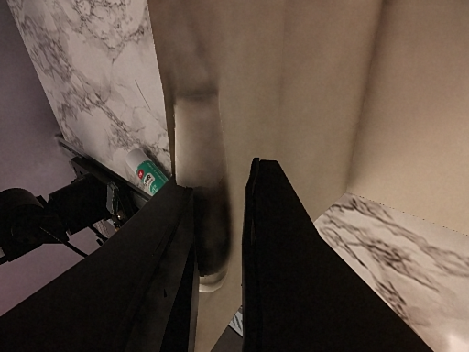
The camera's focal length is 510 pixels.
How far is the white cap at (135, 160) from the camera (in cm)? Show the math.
Actual size ≈ 1.9 cm
Edges: (129, 166), (144, 153)
Apparent size = √((144 - 129)² + (166 - 153)²) = 20 px
Distance = focal length · actual size / apparent size = 510 · 1.9 / 20 = 48.5 cm
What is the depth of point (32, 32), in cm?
67.2
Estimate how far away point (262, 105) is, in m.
0.127
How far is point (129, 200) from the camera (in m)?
0.626
